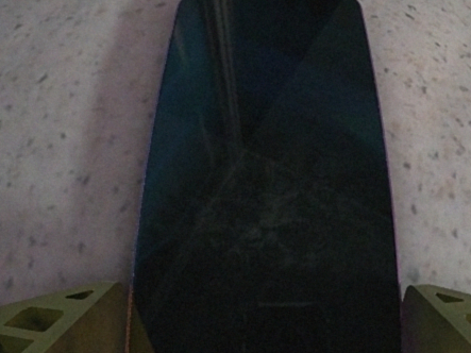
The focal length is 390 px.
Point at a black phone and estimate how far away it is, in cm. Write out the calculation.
Location: (272, 122)
Edge pixels: (139, 200), (393, 200)
Apparent size = 393 − 139 = 254 px
Physical size ≈ 7.0 cm
Distance from the camera = focal length × physical size ÷ apparent size = 390 × 7.0 ÷ 254 = 10.7 cm
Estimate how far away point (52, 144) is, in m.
0.121
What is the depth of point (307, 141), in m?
0.111
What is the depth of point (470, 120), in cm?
12.5
